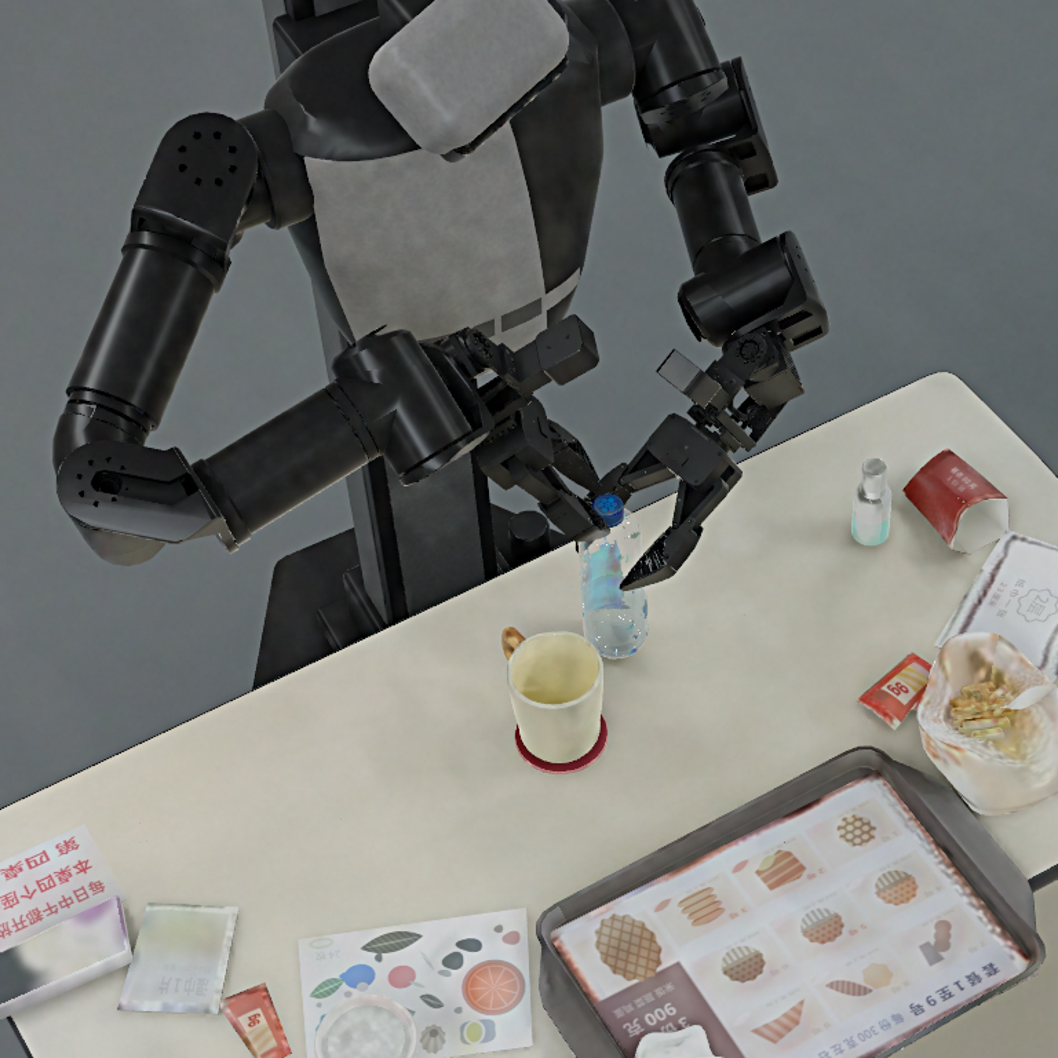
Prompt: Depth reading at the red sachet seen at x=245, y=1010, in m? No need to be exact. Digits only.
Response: 2.2

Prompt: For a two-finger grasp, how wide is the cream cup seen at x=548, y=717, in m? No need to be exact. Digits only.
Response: 0.1

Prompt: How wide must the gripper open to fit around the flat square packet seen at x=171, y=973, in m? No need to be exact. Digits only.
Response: 0.1

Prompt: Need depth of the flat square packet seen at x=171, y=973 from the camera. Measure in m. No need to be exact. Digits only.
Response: 2.3

